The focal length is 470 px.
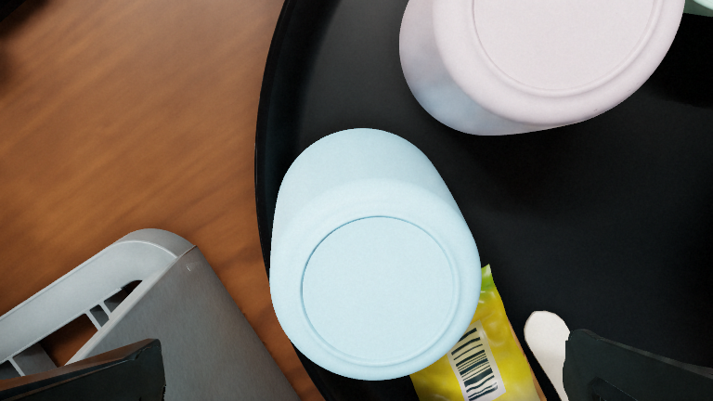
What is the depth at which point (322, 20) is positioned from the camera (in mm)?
194

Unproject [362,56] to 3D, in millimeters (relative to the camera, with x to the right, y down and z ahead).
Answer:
(3, -61, 197)

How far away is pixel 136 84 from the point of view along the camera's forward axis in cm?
21.5

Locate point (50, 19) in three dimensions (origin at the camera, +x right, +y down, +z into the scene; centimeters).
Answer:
(-13.9, -8.3, 21.3)

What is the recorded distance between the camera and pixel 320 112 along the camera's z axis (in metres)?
0.204

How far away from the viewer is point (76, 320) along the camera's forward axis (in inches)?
9.66

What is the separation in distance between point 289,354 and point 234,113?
0.121 metres

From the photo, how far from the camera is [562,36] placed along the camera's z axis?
10.7 centimetres

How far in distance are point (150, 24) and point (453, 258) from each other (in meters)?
0.174

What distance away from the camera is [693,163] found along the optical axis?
0.634 ft

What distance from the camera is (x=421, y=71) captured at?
0.147m

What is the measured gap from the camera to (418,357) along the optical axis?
0.412 ft

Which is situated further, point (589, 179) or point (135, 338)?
point (589, 179)

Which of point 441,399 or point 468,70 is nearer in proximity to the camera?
point 468,70

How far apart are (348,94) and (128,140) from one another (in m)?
0.108

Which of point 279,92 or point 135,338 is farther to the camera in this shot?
point 279,92

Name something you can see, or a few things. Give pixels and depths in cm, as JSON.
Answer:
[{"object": "light blue cup", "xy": [395, 226], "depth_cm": 11.8}]

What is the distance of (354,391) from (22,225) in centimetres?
18.6
